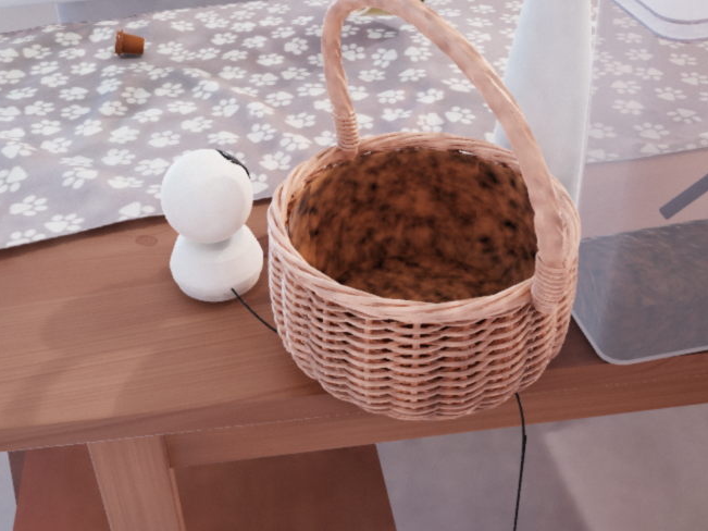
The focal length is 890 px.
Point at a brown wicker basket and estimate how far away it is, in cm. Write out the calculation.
Location: (447, 332)
Endpoints: (375, 413), (480, 54)
Apparent span = sqrt((480 - 375)**2 + (413 - 54)**2) = 374 px
Actual span ~ 23.1 cm
Depth = focal length * actual span / apparent span = 890 * 23.1 / 374 = 55.0 cm
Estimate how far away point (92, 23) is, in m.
1.13
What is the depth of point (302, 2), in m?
1.16
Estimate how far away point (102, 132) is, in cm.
89.0
